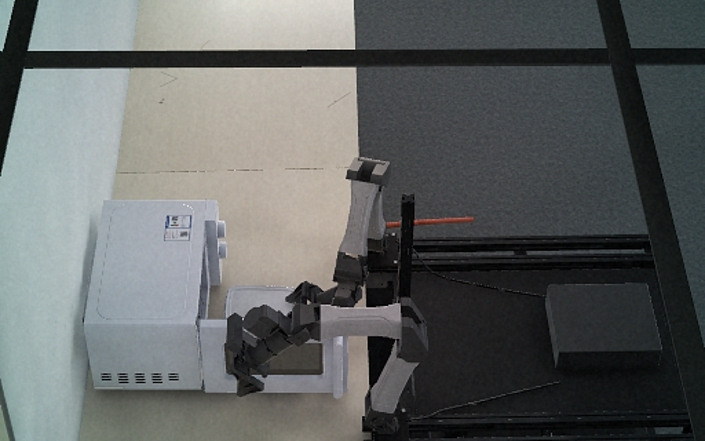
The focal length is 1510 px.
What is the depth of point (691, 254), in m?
5.156
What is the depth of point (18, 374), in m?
2.931
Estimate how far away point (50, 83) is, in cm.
329.4
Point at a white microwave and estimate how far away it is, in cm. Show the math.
Pixel: (149, 341)
Endpoints: (159, 200), (159, 390)
Apparent span = 390 − 200 = 190 px
Real span ≈ 48.9 cm
Depth = focal length × real span ÷ apparent span = 1510 × 48.9 ÷ 190 = 388.6 cm
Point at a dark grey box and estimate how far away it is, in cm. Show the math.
Pixel: (592, 319)
Endpoints: (549, 326), (656, 326)
Apparent span = 656 − 549 = 107 px
Real span ≈ 26.9 cm
Depth = focal length × real span ÷ apparent span = 1510 × 26.9 ÷ 107 = 379.6 cm
